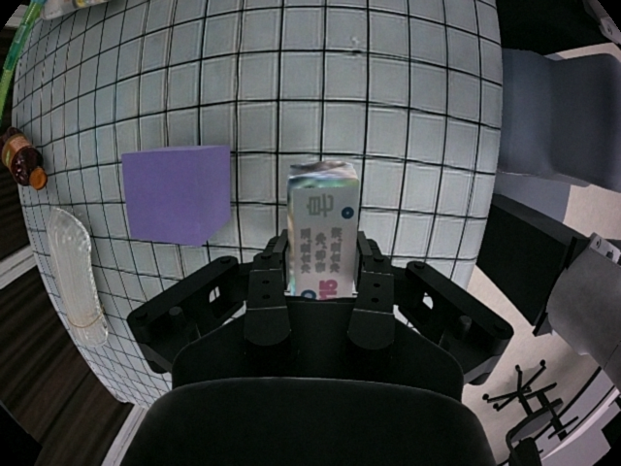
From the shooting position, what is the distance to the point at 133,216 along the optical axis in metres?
0.167

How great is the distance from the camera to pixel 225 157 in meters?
0.201

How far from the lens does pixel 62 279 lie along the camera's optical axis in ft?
0.736

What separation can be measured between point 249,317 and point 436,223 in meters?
0.215

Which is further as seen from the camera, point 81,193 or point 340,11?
point 81,193

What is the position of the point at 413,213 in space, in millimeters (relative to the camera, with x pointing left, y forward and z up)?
(-96, 224, 19)

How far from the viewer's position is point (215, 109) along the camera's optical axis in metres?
0.199

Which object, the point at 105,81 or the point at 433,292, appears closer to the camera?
the point at 433,292

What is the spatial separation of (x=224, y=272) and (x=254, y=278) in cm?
2.1

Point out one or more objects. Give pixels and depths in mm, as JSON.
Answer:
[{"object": "purple cube", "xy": [183, 189], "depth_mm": 157}, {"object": "brown soda bottle", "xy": [31, 162], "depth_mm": 184}]

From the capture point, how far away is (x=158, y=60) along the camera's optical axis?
0.180m

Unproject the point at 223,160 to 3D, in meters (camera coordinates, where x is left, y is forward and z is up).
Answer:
(0.072, 0.198, 0.060)

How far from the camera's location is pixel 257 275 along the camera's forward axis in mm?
91

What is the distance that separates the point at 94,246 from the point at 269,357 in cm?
35.1

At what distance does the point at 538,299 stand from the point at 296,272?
0.394 metres

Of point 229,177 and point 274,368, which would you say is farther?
point 229,177

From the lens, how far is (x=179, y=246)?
0.251 m

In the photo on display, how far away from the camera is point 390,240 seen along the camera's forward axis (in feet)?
0.771
